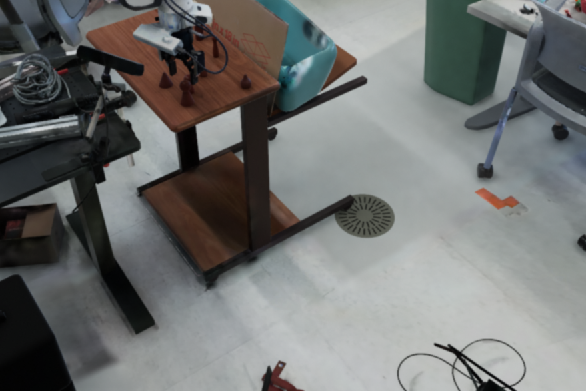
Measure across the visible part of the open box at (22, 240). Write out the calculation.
Real span: about 21.0 cm
Edge pixels: (20, 206), (25, 265)
Apparent span = sqrt((25 - 20)^2 + (265 - 206)^2) = 59 px
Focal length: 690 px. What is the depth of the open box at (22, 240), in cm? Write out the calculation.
Depth = focal length * real span / apparent span = 690 * 21.0 / 59 = 245.6 cm
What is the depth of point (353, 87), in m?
2.22
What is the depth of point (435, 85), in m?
3.13
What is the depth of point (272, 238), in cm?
242.7
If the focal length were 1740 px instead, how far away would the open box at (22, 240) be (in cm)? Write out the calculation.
Depth = focal length * real span / apparent span = 1740 * 21.0 / 59 = 619.3 cm
